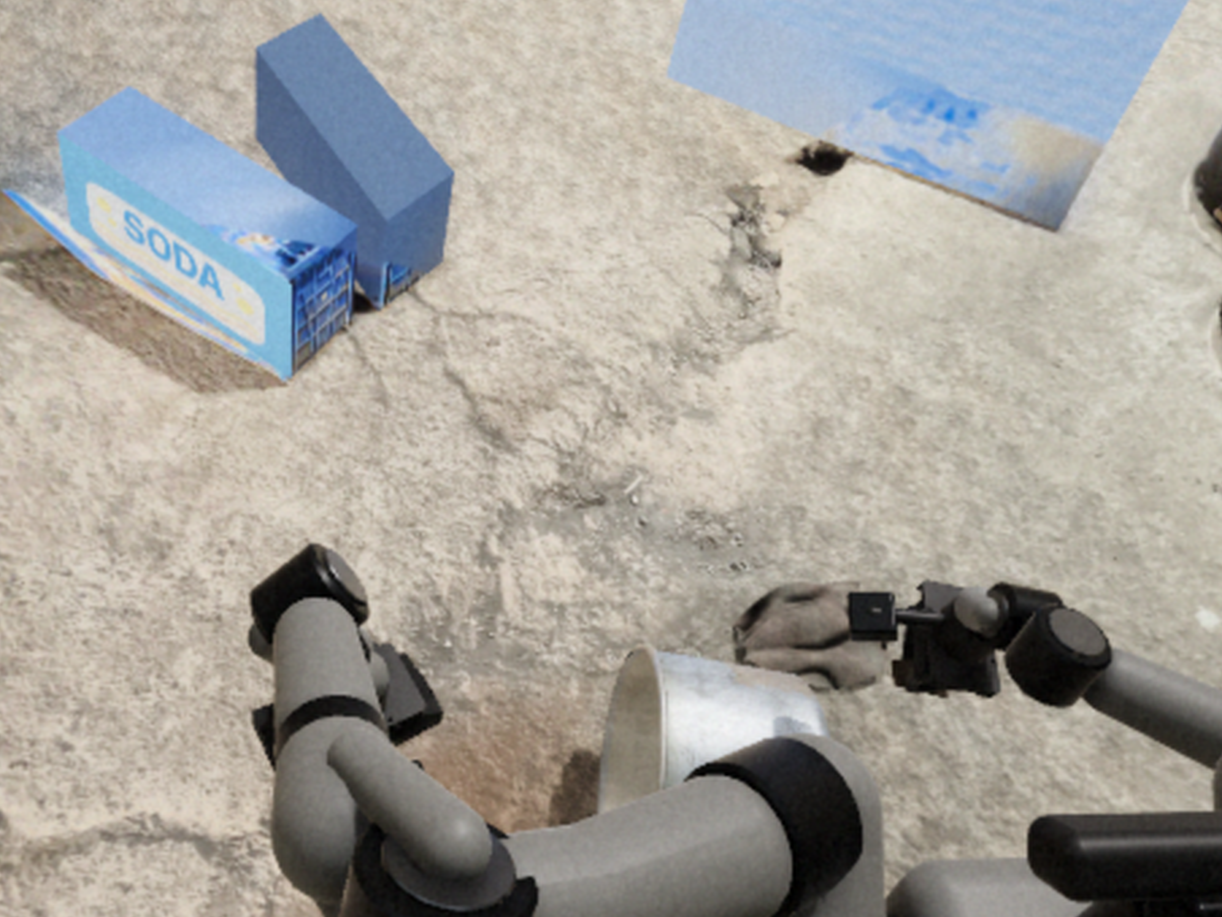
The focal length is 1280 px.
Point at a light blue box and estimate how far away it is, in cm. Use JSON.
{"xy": [177, 171], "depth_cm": 182.3}
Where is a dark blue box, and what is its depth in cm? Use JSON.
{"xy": [398, 201], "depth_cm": 183.2}
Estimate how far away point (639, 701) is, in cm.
141.7
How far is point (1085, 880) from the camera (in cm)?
61.2
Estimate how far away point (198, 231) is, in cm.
175.5
